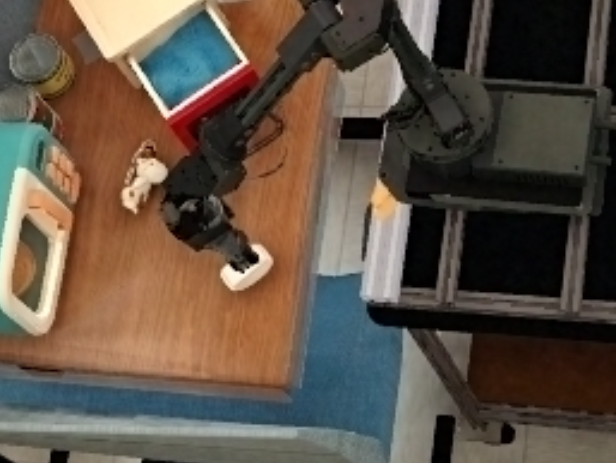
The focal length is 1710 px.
<question>How far is the white brown toy at (154, 171) from where the picture was taken, in m?</question>
<answer>1.94</answer>
<question>What distance separates the tin can at (41, 51) from the camera, in m?</question>
<answer>2.00</answer>
<question>So how much further back is point (506, 442) than the wooden cabinet at (109, 1), then, in m?</question>
<answer>0.47</answer>
<question>Of point (94, 97) and point (459, 445), which one is farther from the camera?</question>
<answer>point (459, 445)</answer>
<question>Looking at this photo, what's the depth of point (504, 94), in m?</question>
<answer>1.82</answer>
<question>How long would a straight line from the wooden cabinet at (109, 1) to point (53, 313) be, in m?</question>
<answer>0.36</answer>
<question>Now find how far the tin can at (41, 51) is from the white brown toy at (154, 171). Answer in m.</question>
<answer>0.21</answer>
